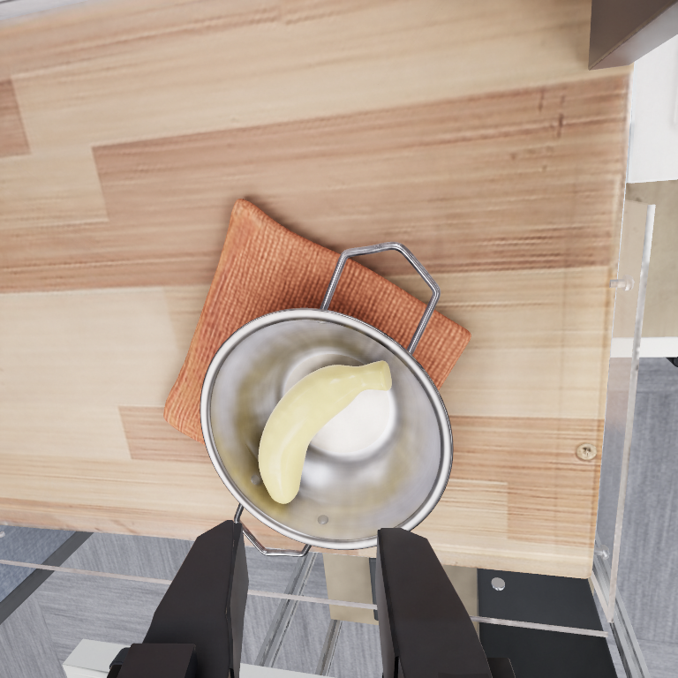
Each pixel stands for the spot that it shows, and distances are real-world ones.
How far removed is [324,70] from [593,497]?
199 millimetres

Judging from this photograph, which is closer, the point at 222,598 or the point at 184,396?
the point at 222,598

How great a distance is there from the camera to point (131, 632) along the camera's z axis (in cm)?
125.3

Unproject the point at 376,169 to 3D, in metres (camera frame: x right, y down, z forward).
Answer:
(0.014, -0.063, 0.183)

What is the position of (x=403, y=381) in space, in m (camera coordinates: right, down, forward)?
(0.026, 0.017, 0.195)

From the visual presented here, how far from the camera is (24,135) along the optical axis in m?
0.21

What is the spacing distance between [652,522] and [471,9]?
3.057 ft

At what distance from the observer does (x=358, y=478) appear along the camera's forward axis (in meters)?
0.21

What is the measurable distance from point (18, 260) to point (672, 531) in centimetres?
100.1

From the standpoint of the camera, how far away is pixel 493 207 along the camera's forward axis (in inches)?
6.99

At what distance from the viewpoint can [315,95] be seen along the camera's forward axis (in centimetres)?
17.9

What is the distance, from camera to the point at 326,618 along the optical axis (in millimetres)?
1080

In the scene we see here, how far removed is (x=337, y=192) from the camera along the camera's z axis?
0.19m

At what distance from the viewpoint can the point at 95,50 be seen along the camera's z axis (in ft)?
0.63

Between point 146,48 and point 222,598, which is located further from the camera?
point 146,48

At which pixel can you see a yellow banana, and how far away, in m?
(307, 400), 0.189 m

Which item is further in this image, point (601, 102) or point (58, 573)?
point (58, 573)

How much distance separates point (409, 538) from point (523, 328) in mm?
99
